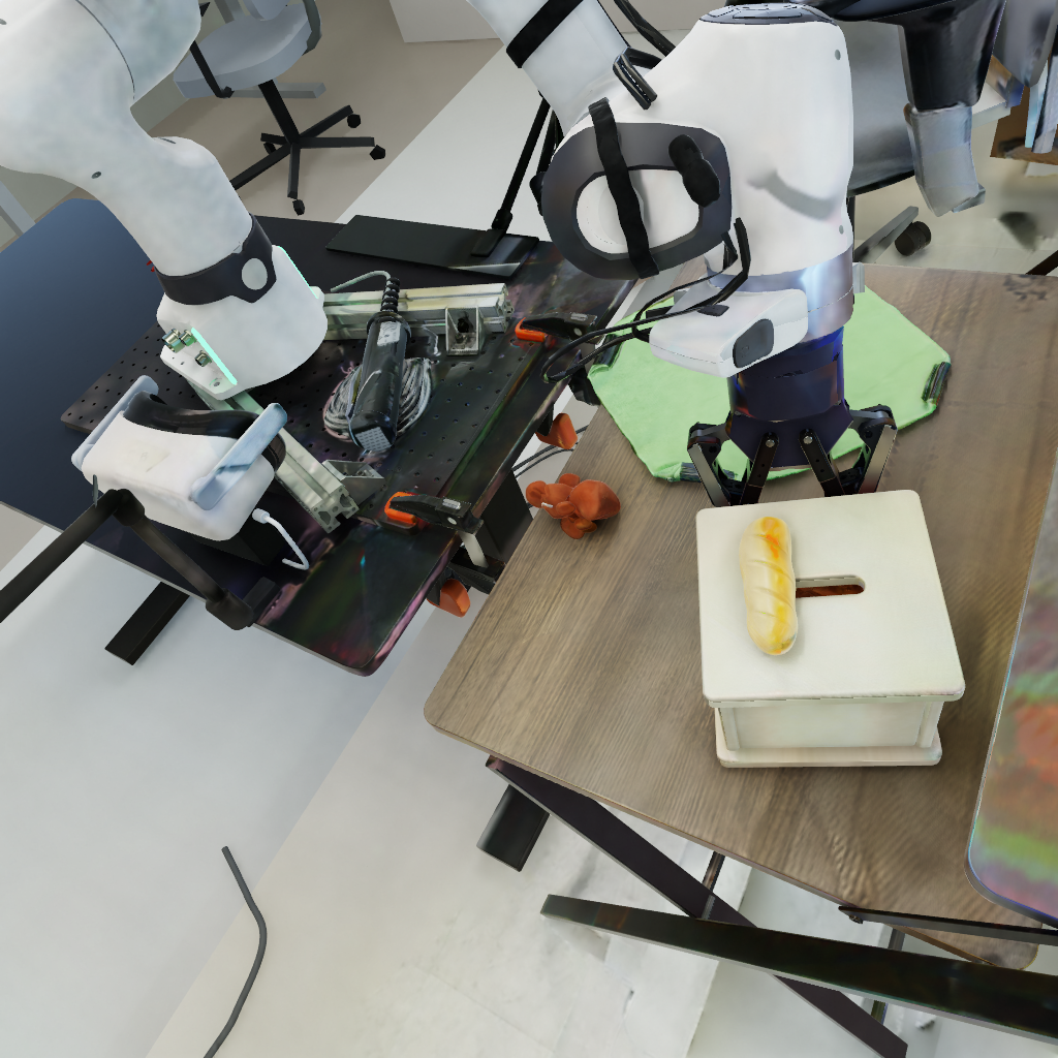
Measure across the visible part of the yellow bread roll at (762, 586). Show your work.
Physical size ~ 3.2 cm
Opposite edges: (743, 588), (795, 583)
Size in pixels = sqrt((795 - 743)**2 + (588 - 583)**2) = 52 px
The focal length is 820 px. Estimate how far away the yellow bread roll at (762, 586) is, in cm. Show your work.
Distance = focal length * physical size / size in pixels = 820 * 3.2 / 52 = 50.5 cm
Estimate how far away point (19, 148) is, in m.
0.653
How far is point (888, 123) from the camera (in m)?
1.303
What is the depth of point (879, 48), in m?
1.433
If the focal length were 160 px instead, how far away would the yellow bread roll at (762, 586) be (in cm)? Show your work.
Distance = focal length * physical size / size in pixels = 160 * 3.2 / 52 = 9.8 cm
